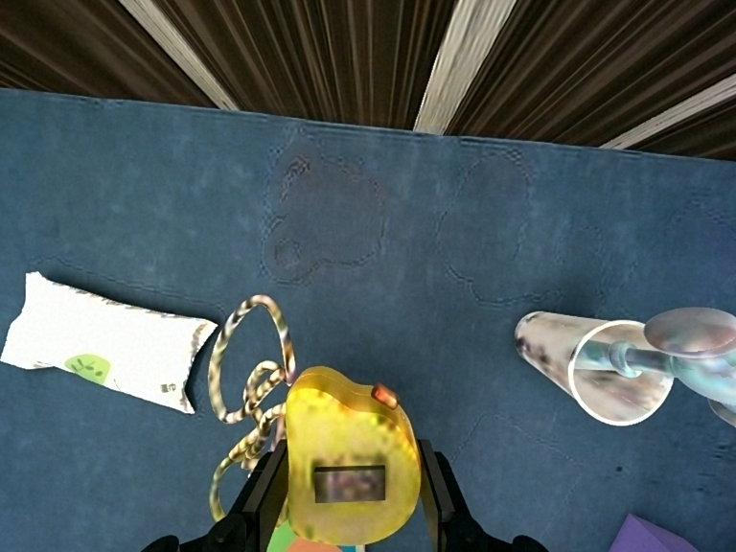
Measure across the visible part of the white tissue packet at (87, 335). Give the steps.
Real size ≈ 19.2 cm
Edges: (18, 316), (191, 365)
Size in the image = √((191 − 18)² + (365 − 316)²) = 180 px
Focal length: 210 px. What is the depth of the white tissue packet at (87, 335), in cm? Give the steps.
Depth = focal length × real size / size in the image = 210 × 19.2 / 180 = 22.4 cm
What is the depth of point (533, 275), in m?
0.236
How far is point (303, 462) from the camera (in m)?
0.101
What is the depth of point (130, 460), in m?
0.242
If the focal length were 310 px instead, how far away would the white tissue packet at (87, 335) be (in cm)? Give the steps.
Depth = focal length × real size / size in the image = 310 × 19.2 / 180 = 33.1 cm
